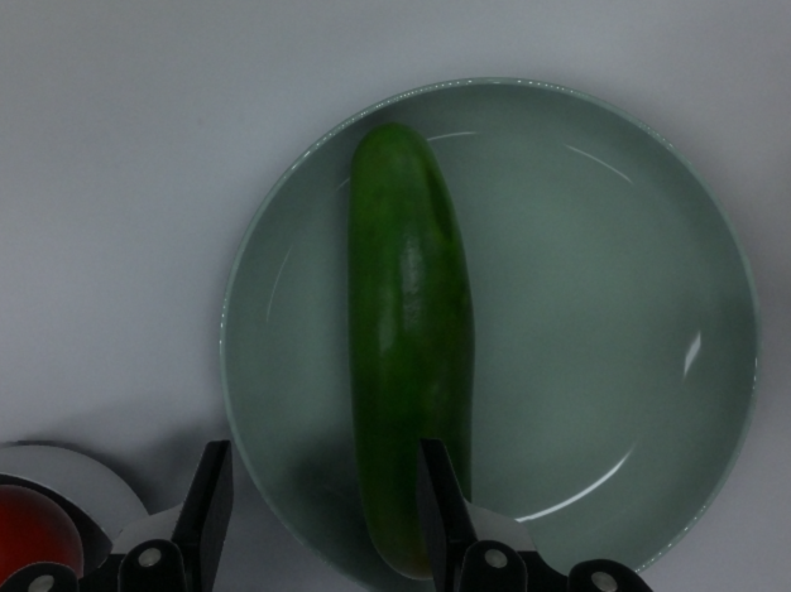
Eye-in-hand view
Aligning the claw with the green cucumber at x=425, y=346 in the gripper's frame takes 3 centimetres right and 2 centimetres up.
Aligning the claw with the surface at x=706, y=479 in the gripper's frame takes 14 centimetres right and 3 centimetres down.
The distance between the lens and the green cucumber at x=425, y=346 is 17 centimetres.
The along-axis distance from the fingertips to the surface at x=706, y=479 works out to 4 centimetres.
